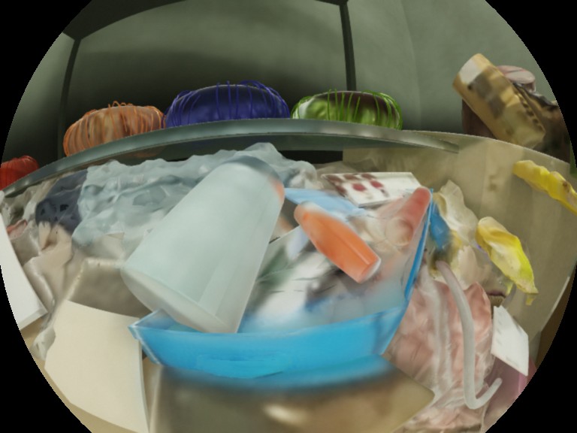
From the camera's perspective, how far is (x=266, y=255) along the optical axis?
0.086m

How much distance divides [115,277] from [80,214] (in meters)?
0.073

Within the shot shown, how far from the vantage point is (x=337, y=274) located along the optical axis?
8.4 centimetres

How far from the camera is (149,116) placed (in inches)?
6.88

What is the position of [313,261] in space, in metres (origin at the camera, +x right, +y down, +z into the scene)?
(0.011, 0.020, 0.088)

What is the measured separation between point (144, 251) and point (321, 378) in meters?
0.067

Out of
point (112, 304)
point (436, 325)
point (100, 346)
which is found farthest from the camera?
point (436, 325)

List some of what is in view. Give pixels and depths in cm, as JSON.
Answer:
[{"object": "gold patterned tin", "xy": [473, 92], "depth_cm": 12.8}, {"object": "cream card", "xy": [116, 359], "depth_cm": 3.6}, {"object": "pale tapered cylinder", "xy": [202, 288], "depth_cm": 4.4}]

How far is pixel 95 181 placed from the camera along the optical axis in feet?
0.402

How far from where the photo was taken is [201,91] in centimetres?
15.9

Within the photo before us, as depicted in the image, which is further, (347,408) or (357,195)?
(357,195)

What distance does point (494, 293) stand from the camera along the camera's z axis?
94 millimetres

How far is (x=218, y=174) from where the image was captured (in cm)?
8.1

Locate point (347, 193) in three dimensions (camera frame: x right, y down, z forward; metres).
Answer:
(0.042, -0.016, 0.139)

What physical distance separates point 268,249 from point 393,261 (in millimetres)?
62

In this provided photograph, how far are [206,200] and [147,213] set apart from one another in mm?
81

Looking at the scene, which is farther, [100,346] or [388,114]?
[388,114]

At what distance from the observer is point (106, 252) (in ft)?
0.272
